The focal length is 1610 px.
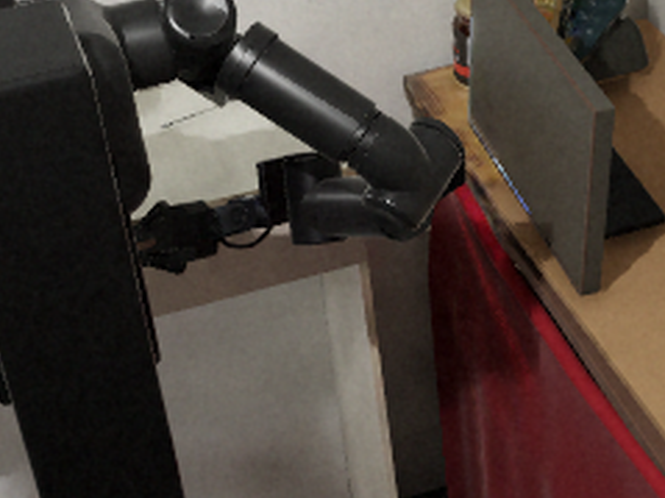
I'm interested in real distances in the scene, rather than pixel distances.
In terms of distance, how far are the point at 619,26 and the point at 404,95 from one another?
39.6 cm

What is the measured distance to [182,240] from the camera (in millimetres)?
2090

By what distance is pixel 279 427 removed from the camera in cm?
304.3

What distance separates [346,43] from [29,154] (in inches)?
48.12

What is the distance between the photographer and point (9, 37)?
5.102 ft

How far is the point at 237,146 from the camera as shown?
2438mm

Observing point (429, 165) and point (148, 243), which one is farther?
point (148, 243)

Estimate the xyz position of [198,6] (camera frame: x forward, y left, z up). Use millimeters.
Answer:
(1804, 148, 270)

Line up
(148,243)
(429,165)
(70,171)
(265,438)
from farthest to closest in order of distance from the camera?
(265,438) > (148,243) > (429,165) > (70,171)

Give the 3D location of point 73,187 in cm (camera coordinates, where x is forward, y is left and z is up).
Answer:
(154.5, 24.4, 5.8)

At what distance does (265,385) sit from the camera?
2.981m

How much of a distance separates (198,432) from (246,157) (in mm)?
764

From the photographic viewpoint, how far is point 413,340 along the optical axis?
306.9cm

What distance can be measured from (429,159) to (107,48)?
0.396 m

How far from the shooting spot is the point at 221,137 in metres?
2.464

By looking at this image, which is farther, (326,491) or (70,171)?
(326,491)

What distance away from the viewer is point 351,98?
5.982 feet
